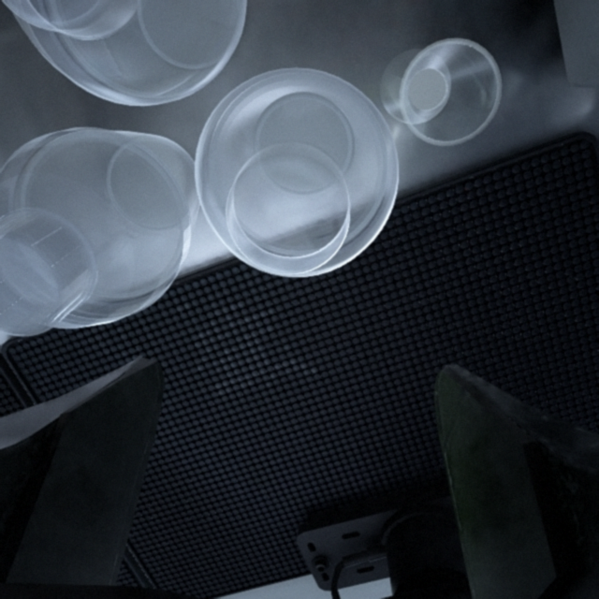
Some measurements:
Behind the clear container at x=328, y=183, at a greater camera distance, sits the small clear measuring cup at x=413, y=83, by 12.4 cm.
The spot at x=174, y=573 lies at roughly 51.0 cm from the camera.
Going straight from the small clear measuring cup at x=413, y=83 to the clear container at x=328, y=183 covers 15.7 cm.
